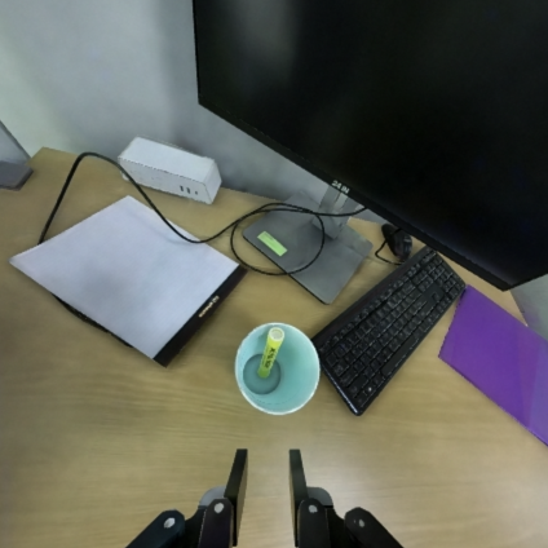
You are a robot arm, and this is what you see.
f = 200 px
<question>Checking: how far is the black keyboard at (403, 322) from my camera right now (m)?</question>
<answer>About 0.39 m from the camera.</answer>
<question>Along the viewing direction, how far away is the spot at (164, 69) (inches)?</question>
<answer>I'd say 16 in.</answer>
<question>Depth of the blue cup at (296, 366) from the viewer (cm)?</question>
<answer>Its depth is about 27 cm.</answer>
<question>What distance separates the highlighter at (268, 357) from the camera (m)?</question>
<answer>Estimated at 0.26 m.</answer>
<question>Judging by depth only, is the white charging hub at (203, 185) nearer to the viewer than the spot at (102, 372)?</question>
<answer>No.</answer>
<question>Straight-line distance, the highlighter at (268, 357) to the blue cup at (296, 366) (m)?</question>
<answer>It comes to 0.04 m.</answer>
